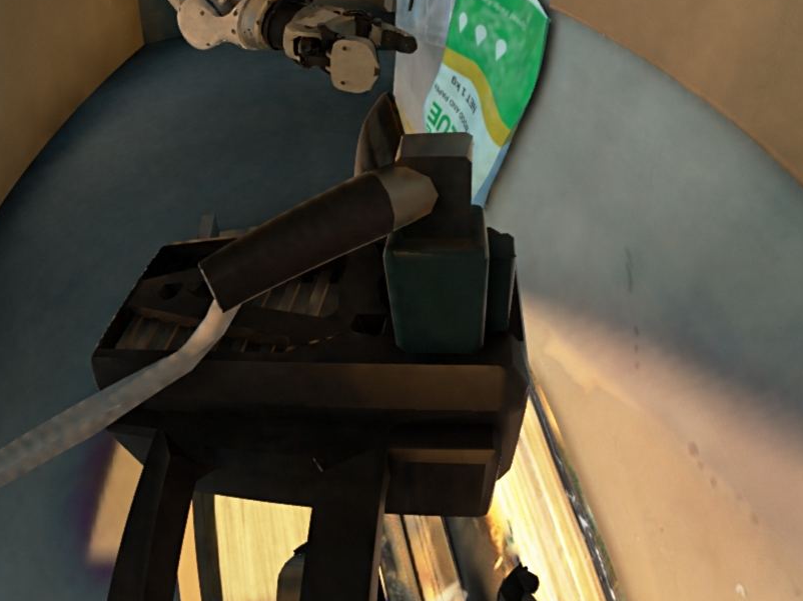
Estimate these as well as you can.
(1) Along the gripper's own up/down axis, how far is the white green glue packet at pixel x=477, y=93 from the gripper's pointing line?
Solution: Shift 0.315 m up to line up.
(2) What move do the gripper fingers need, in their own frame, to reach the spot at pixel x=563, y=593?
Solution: 0.083 m right, 0.058 m down and 0.077 m forward in the hand's frame.
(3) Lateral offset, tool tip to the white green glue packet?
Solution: Best guess: 0.030 m right.
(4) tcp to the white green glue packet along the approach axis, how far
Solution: 0.139 m forward.
